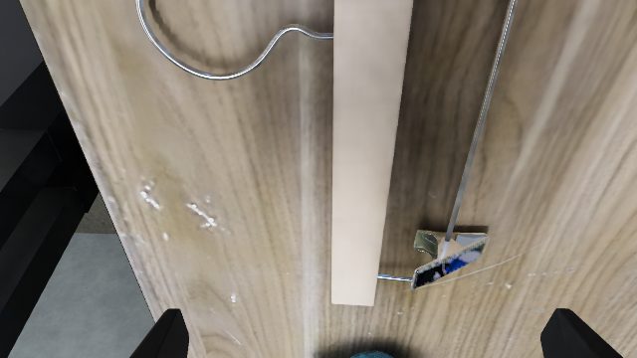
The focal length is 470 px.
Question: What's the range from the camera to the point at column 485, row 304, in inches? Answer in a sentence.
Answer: The point at column 485, row 304 has a depth from the camera of 12.4 in.

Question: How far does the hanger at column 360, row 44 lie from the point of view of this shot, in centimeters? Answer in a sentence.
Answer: Along the camera's viewing axis, the hanger at column 360, row 44 is 17.4 cm out.

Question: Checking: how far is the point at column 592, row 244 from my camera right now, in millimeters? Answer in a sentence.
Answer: The point at column 592, row 244 has a depth from the camera of 271 mm.

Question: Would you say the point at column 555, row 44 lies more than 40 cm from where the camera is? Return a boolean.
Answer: False

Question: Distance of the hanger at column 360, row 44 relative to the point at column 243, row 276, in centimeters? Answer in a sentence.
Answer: The actual distance between the point at column 243, row 276 and the hanger at column 360, row 44 is close to 18.2 cm.

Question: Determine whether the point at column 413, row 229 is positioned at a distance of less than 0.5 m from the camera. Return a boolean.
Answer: True

